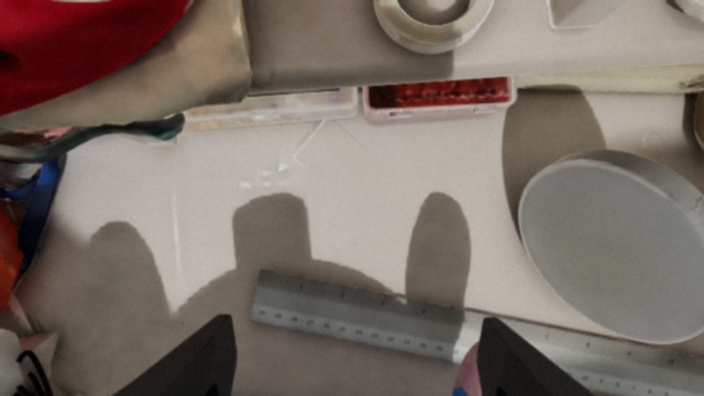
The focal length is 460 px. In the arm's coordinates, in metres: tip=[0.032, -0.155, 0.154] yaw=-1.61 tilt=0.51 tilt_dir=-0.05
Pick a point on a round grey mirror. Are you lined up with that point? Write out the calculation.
Round grey mirror: pixel (612, 204)
Where the gripper would land: (354, 256)
Gap right in the image ≈ 0.118 m
Gap up in the image ≈ 0.034 m
Image right, in the arm's axes = (cos(yaw), sin(yaw)) = (cos(-1.61), sin(-1.61)) = (-0.039, -0.999)
Image up, in the arm's axes = (-sin(yaw), cos(yaw)) = (0.999, -0.039)
Move = gap right × image right + gap up × image up = 0.118 × (-0.039, -0.999) + 0.034 × (0.999, -0.039) = (0.029, -0.119) m
Goal = tip + move = (0.032, -0.155) + (0.029, -0.119) = (0.061, -0.274) m
Length of the move = √(0.029² + (-0.119)²) = 0.122 m
Lined up (within 0.02 m)? 0.122 ≥ 0.02, so no
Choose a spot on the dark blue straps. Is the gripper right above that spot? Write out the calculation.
Dark blue straps: pixel (39, 212)
Where the gripper would land: (354, 256)
Gap right in the image ≈ -0.190 m
Gap up in the image ≈ 0.025 m
Image right, in the arm's axes = (cos(yaw), sin(yaw)) = (cos(-1.61), sin(-1.61)) = (-0.039, -0.999)
Image up, in the arm's axes = (-sin(yaw), cos(yaw)) = (0.999, -0.039)
Move = gap right × image right + gap up × image up = -0.190 × (-0.039, -0.999) + 0.025 × (0.999, -0.039) = (0.032, 0.189) m
Goal = tip + move = (0.032, -0.155) + (0.032, 0.189) = (0.064, 0.034) m
Length of the move = √(0.032² + 0.189²) = 0.192 m
Lined up (within 0.02 m)? 0.192 ≥ 0.02, so no
